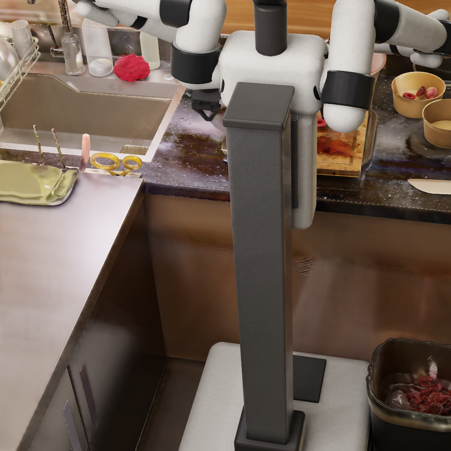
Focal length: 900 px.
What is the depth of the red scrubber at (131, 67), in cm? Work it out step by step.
Real size ≈ 10.2 cm
Endpoints: (114, 72), (148, 63)
Apparent size = √((148 - 114)² + (72 - 63)²) = 35 px
Depth = focal length · real size / apparent size = 900 · 10.2 / 35 = 262.3 cm
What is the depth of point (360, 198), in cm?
214.0
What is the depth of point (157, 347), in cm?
252.0
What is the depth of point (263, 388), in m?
2.061
